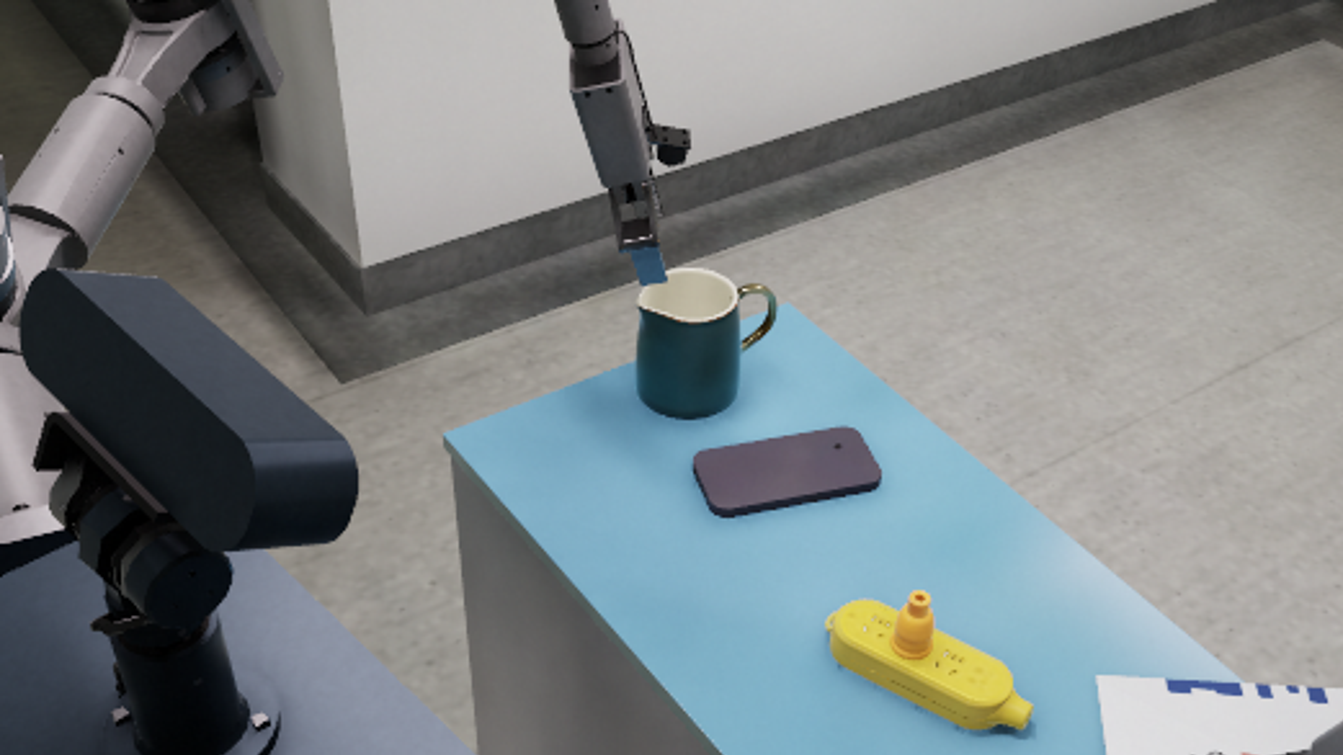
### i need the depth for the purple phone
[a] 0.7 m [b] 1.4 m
b

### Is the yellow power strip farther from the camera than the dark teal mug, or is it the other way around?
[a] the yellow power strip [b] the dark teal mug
b

